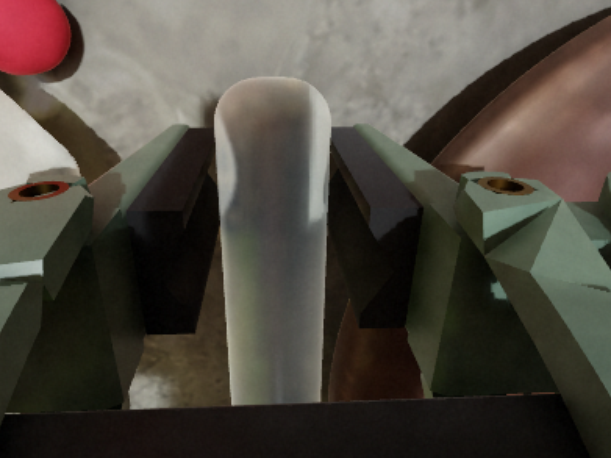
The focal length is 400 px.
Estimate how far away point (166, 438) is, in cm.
2.3
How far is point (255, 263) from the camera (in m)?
0.091
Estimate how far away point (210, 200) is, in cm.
9.5
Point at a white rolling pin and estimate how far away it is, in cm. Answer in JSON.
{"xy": [261, 221], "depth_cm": 8.7}
